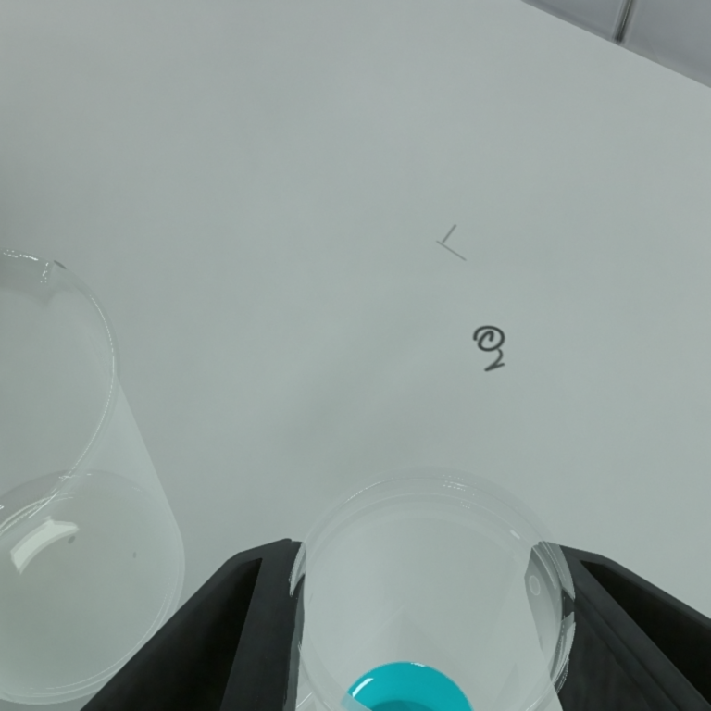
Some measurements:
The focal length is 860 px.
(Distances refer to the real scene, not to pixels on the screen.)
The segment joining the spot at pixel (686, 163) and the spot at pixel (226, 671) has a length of 33.0 cm.
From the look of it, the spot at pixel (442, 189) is 35.4 cm from the camera.
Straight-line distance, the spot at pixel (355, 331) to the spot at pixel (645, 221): 12.9 cm.
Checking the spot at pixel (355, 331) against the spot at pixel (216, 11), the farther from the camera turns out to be the spot at pixel (216, 11).
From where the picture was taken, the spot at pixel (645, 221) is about 34.4 cm away.
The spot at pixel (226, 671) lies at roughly 9.7 cm from the camera.
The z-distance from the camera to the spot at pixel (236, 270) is 32.8 cm.
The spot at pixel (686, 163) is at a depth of 36.4 cm.
